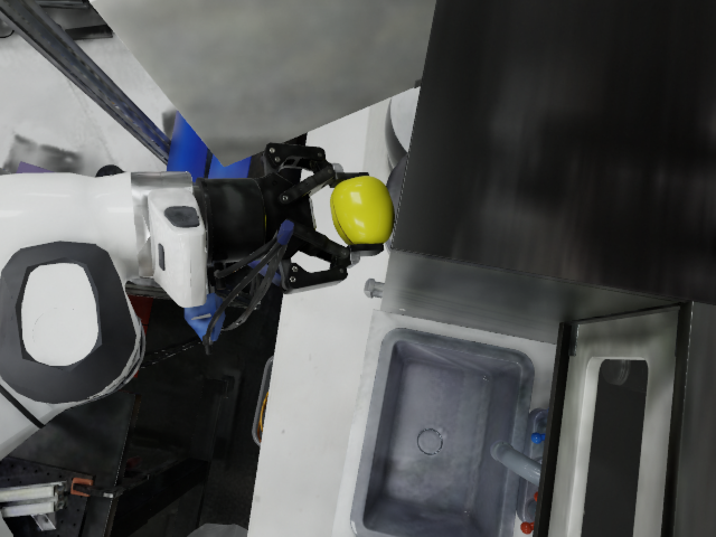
Input: Say the depth of the spot at pixel x=26, y=105. [inches]
Output: 55.6
Input: the depth at the spot at pixel x=280, y=354? [inches]
Output: 44.4
Input: Between the spot at pixel x=9, y=60 and the spot at pixel x=197, y=329, what's closest to the camera?
Output: spot at pixel x=197, y=329
Input: How far away from the viewer does the spot at pixel x=610, y=179 sit? [inches]
Output: 10.1
Input: distance from camera to the spot at pixel x=460, y=355? [inches]
Output: 24.3
